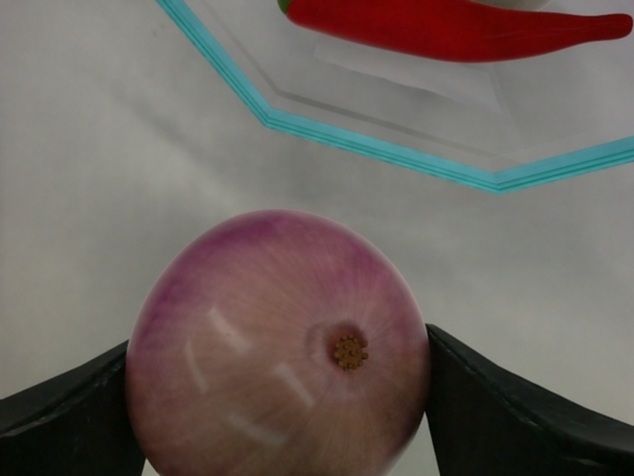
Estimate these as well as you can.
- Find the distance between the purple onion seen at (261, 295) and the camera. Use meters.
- 0.103 meters.
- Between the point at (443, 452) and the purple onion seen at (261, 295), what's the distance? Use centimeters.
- 6.5 centimeters.
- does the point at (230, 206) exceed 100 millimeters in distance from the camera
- Yep.
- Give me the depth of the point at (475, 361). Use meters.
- 0.108 meters.
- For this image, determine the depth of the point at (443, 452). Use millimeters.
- 122 millimeters.
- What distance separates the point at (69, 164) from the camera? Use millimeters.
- 285 millimeters.
